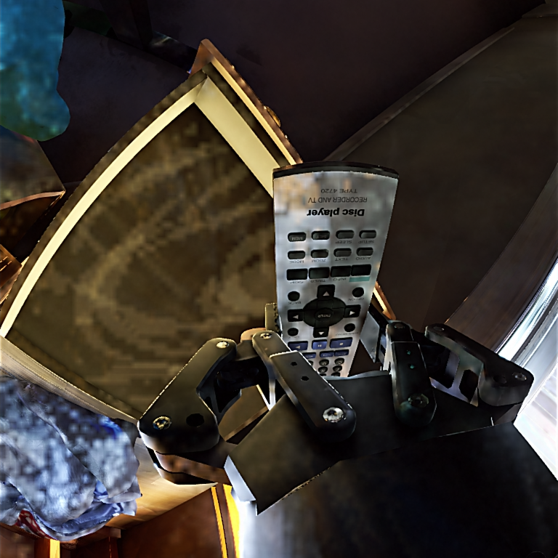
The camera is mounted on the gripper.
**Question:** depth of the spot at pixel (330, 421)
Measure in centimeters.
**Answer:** around 6.7 cm

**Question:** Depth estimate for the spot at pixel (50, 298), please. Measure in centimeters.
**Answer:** around 29.7 cm

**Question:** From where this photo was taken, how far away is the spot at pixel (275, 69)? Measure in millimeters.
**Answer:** around 781 mm

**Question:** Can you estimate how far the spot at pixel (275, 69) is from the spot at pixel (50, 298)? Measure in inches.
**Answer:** around 36.2 in

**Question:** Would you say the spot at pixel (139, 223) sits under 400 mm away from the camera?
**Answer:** yes

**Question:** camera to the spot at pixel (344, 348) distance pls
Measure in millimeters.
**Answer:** around 171 mm

